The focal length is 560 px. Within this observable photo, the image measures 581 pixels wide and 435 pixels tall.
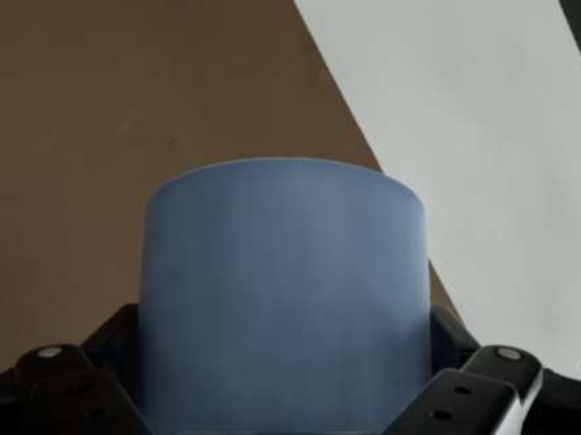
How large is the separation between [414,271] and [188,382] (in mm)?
57

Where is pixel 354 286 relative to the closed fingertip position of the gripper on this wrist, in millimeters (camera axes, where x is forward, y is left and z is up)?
(-41, -15, 18)

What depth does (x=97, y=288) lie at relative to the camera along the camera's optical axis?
0.36 meters

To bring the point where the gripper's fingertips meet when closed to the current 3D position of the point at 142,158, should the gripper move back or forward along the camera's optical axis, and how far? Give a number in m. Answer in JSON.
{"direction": "forward", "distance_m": 0.237}

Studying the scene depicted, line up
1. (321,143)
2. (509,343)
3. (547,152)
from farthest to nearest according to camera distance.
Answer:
1. (547,152)
2. (509,343)
3. (321,143)

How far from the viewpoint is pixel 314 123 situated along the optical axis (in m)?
0.51

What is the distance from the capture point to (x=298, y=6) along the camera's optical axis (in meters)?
0.53

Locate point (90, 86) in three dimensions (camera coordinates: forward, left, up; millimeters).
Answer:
(381, 135, 88)

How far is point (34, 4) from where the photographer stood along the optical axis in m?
0.37

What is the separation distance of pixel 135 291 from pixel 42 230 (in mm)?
70

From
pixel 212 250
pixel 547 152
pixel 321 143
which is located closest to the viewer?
pixel 212 250

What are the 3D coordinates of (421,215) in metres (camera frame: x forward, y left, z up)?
(0.143, -0.033, 0.001)

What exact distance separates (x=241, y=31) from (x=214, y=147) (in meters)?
0.11

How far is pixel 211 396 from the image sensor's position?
0.365 feet

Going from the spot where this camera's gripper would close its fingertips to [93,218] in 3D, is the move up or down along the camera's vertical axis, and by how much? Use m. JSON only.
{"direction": "up", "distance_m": 0.032}

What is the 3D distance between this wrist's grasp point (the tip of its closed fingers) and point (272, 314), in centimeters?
4.7

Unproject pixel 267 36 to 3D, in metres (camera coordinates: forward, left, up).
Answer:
(0.489, 0.020, 0.158)

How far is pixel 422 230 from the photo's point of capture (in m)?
0.14

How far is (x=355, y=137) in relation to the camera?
540 mm

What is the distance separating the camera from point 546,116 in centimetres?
82.3

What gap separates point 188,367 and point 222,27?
39.3 cm

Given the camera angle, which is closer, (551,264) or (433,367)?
(433,367)

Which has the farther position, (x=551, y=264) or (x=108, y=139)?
(x=551, y=264)

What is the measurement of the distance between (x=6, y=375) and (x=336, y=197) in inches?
2.95

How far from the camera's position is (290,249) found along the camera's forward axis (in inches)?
4.64

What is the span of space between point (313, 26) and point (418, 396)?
1.641 feet
